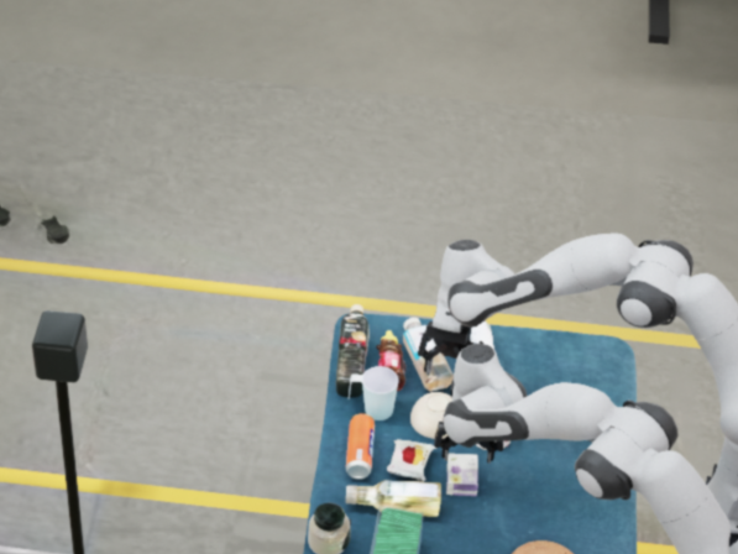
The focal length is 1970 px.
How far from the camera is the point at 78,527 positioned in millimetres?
3059

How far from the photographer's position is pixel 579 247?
158.55 inches

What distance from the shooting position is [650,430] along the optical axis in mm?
3675

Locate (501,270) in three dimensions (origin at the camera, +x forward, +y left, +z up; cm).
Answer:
(422.4, -28.4, 1.5)

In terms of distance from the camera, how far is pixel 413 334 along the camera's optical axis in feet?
14.976

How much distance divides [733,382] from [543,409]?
0.444m

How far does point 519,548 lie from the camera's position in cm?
417.8

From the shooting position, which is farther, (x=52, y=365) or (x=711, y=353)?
(x=711, y=353)

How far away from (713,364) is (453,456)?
2.127ft

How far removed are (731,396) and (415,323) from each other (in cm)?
89.4

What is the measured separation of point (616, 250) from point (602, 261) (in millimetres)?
35

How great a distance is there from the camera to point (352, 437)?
14.223 feet

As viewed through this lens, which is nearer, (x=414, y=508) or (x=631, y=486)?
(x=631, y=486)

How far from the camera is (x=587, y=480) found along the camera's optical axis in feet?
11.983

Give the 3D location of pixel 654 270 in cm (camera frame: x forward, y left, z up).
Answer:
(395.8, -57.4, 1.4)

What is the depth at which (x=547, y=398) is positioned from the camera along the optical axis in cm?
378.1

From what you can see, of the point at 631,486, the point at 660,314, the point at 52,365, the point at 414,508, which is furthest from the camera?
the point at 414,508
